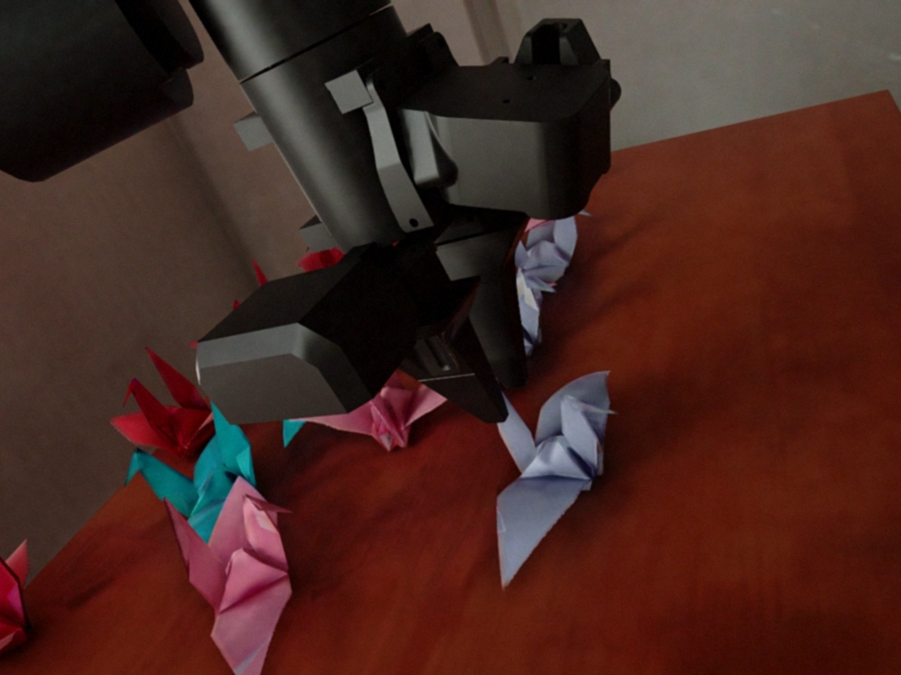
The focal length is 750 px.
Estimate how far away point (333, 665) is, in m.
0.28
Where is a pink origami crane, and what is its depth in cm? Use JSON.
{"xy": [257, 588], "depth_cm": 31.8}
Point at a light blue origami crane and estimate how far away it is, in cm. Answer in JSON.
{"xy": [559, 485], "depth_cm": 30.8}
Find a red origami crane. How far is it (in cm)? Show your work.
Position in the image: (169, 427)
Endpoints: (128, 385), (201, 444)
Apparent size = sqrt((201 - 128)**2 + (444 - 385)**2) = 94 px
True size ~ 5.5 cm
Depth = focal length * true size / apparent size = 750 * 5.5 / 94 = 43.9 cm
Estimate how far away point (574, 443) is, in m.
0.31
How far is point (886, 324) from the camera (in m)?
0.36
